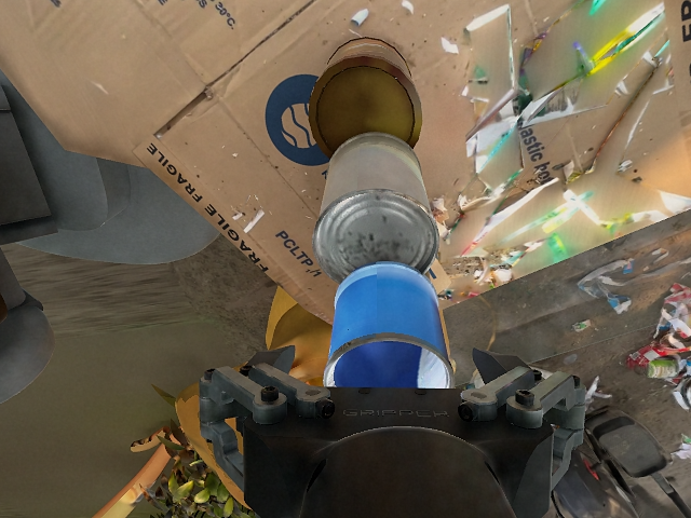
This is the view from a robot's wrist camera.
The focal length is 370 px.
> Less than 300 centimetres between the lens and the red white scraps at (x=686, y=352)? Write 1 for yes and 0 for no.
1
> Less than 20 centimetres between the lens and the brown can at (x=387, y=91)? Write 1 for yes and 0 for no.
0
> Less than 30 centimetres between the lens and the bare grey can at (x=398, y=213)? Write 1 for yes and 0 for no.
1
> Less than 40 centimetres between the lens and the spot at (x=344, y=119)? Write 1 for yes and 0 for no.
1
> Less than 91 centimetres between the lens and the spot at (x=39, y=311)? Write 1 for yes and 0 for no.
1
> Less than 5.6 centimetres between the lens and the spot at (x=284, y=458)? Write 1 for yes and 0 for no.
0
